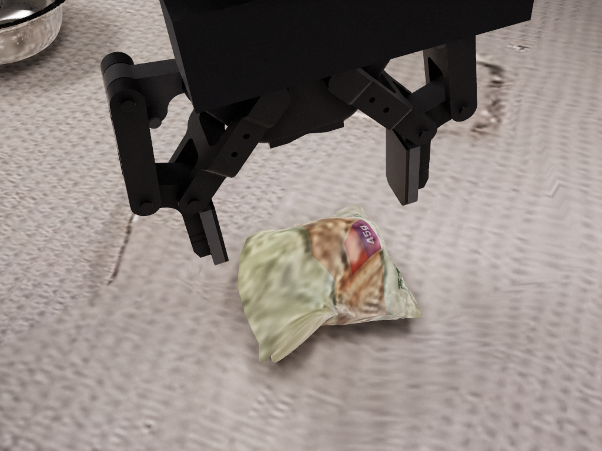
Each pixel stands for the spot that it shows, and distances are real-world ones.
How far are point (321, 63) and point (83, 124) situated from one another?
0.34 m

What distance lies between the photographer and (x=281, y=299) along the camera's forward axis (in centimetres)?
32.9

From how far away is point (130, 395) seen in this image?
1.053 ft

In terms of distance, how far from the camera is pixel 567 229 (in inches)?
15.59

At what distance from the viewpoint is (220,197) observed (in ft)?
1.36

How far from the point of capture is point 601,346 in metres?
0.34

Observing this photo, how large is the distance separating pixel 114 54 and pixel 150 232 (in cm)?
16.4

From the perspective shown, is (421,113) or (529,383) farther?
(529,383)

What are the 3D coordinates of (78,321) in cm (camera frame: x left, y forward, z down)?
(11.3, 35.0, 4.9)

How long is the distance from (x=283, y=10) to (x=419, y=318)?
22.9cm

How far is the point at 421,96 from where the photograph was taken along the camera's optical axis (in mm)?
296

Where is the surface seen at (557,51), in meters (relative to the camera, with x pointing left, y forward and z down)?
(-0.196, 0.528, -0.133)

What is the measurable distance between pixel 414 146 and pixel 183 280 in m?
0.15

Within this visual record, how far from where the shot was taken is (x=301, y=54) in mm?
164

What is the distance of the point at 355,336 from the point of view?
345 millimetres

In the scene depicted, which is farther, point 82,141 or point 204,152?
point 82,141

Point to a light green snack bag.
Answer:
(301, 299)

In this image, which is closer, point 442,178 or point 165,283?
point 165,283
